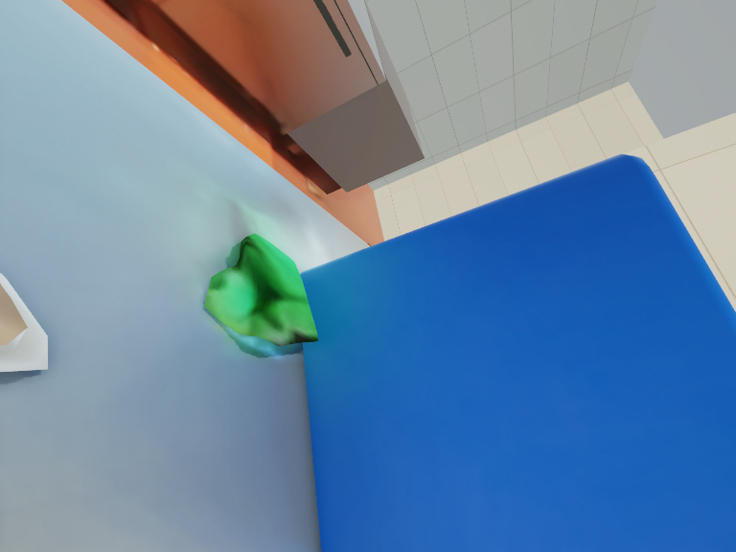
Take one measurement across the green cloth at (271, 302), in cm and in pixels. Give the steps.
Physical size ≈ 12.0 cm
Endpoints: (229, 267), (317, 341)
Size in pixels = √((317 - 229)² + (341 - 267)²) = 115 px
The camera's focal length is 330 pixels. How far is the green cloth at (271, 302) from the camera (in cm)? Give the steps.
Depth = focal length × physical size / size in pixels = 330 × 12.0 / 115 = 34.4 cm
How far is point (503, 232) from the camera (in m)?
0.321
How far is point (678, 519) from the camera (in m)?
0.222
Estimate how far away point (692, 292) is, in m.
0.250
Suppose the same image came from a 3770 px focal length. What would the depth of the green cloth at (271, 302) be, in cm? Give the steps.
Depth = focal length × physical size / size in pixels = 3770 × 12.0 / 115 = 393.4 cm
